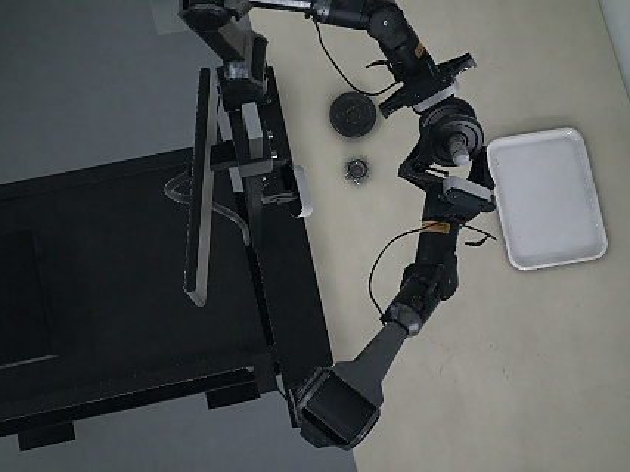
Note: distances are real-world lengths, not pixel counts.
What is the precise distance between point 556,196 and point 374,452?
607 mm

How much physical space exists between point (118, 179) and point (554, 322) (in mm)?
874

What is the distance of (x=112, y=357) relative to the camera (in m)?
1.556

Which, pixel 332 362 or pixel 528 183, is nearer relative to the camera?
pixel 332 362

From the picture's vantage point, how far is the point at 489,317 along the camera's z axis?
5.327ft

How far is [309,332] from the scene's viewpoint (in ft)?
5.137

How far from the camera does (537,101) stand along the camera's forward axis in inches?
67.15

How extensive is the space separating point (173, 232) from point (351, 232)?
13.39 inches

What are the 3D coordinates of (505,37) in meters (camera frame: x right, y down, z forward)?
(0.385, -0.401, 1.725)

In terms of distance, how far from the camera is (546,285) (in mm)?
1642

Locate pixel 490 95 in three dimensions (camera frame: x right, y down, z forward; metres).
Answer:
(0.350, -0.281, 1.701)

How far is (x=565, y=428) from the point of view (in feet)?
5.239

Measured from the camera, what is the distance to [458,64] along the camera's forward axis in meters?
1.338

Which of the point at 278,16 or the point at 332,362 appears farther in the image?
the point at 278,16

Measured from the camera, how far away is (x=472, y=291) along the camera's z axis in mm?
1630

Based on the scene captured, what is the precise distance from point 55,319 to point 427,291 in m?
0.730

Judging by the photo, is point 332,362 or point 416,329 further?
point 332,362
